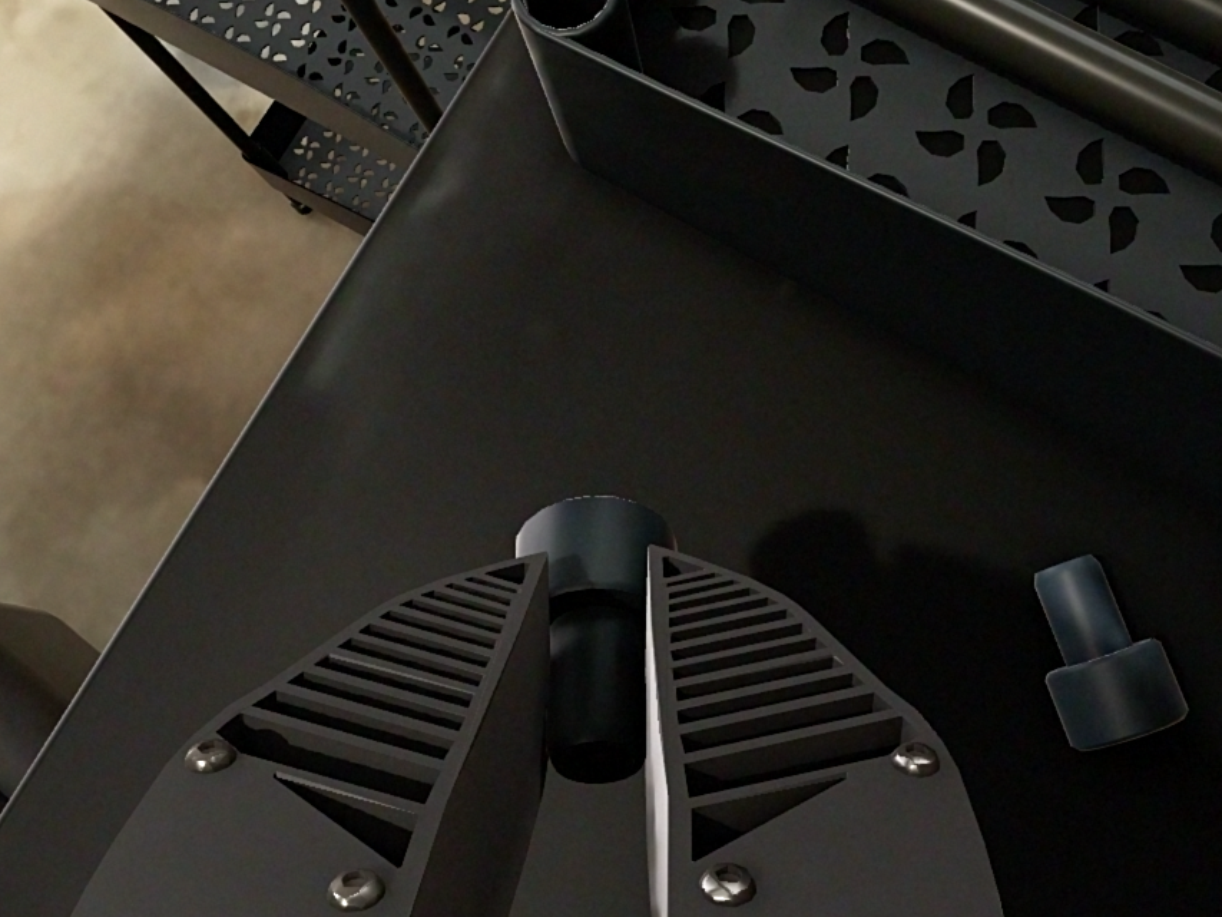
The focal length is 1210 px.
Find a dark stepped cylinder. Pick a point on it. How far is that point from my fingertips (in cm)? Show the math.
Where the fingertips would meet: at (598, 659), depth ≈ 13.8 cm
Dark stepped cylinder: at (1076, 593), depth ≈ 20.7 cm
Ahead = object depth - fingertip depth = 20.7 - 13.8 = 6.9 cm
Right of the fingertips ≈ 7.7 cm
Down from the fingertips ≈ -0.2 cm
Total distance = √(ahead² + right² + down²) = √(6.9² + 7.7² + (-0.2)²) = 10.3 cm
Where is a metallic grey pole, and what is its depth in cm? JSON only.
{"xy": [974, 2], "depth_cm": 22.7}
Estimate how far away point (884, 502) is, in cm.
22.8
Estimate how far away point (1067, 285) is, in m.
0.182
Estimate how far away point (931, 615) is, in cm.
22.4
